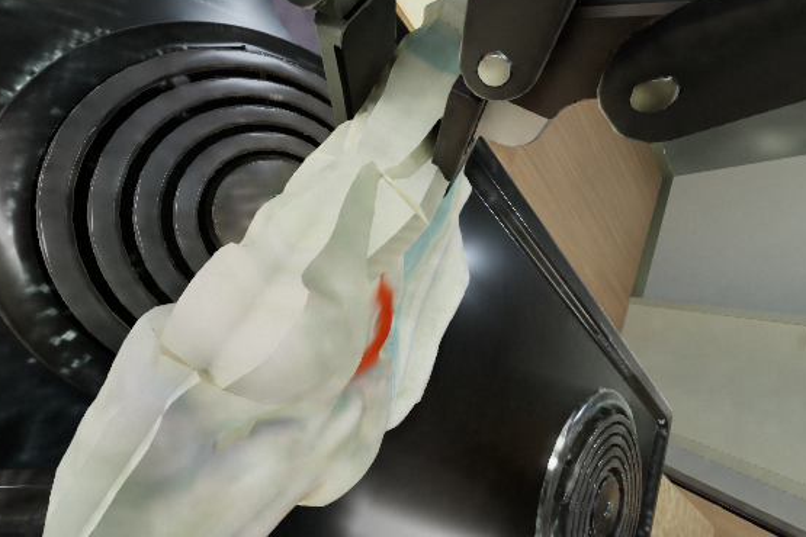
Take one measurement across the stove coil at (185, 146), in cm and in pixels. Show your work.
Actual size ≈ 12.0 cm
Opposite edges: (50, 276), (279, 58)
Size in pixels = √((279 - 50)² + (276 - 58)²) = 316 px
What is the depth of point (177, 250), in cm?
14.1
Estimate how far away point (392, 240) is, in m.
0.06
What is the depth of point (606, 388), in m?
0.33
